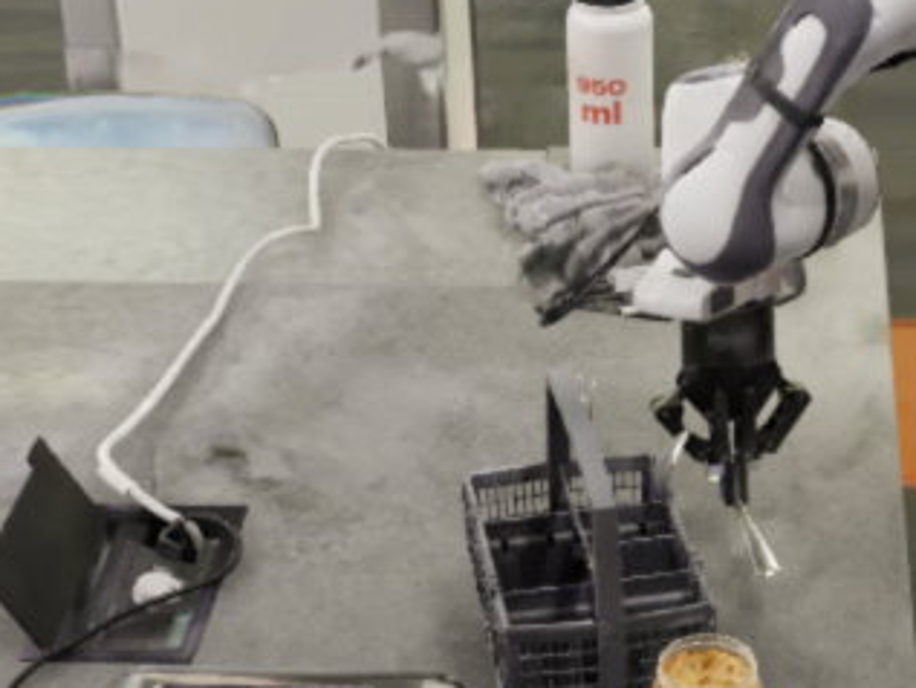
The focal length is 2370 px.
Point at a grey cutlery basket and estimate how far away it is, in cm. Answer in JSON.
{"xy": [622, 594], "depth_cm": 172.1}
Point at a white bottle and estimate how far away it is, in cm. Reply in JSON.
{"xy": [602, 50], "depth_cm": 248.6}
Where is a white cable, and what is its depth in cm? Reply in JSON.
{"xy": [108, 475], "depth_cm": 200.8}
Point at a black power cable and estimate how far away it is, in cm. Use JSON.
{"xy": [169, 547], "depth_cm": 197.9}
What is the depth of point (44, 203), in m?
2.59
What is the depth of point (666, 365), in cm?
223.8
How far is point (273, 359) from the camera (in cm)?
225.8
